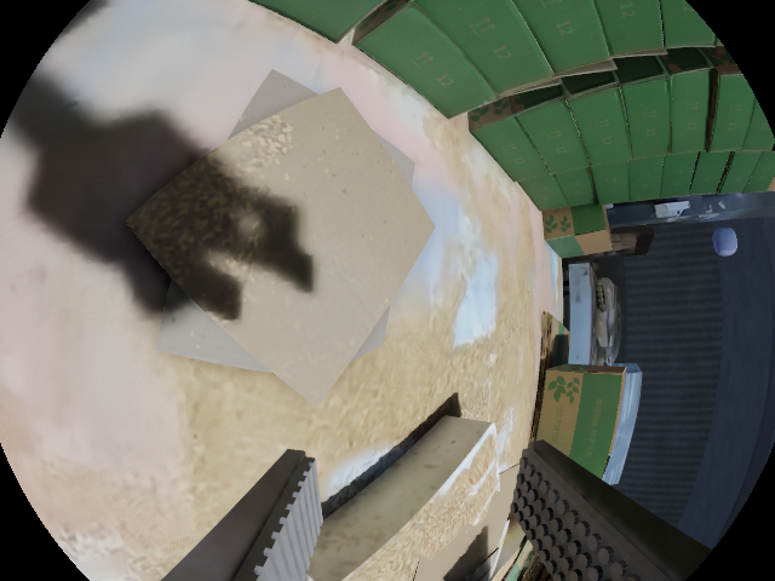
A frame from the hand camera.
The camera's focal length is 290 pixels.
- the green carton @ 507,50 or the spot at pixel 344,341 nearest fingertips: the spot at pixel 344,341
- sideways offset of the spot at pixel 258,195 from fingertips: 3.7 inches to the left
- the spot at pixel 258,195 distance along gripper axis: 4.0 inches
